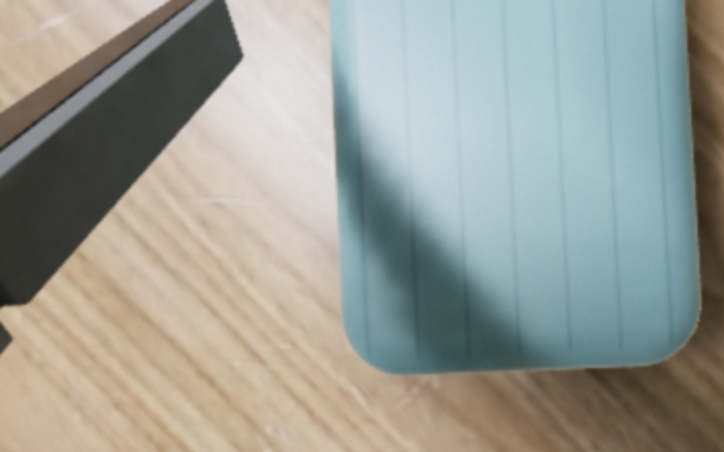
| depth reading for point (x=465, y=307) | 112 millimetres |
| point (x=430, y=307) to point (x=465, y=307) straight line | 7 millimetres |
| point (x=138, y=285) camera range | 186 millimetres |
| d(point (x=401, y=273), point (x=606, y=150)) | 45 millimetres |
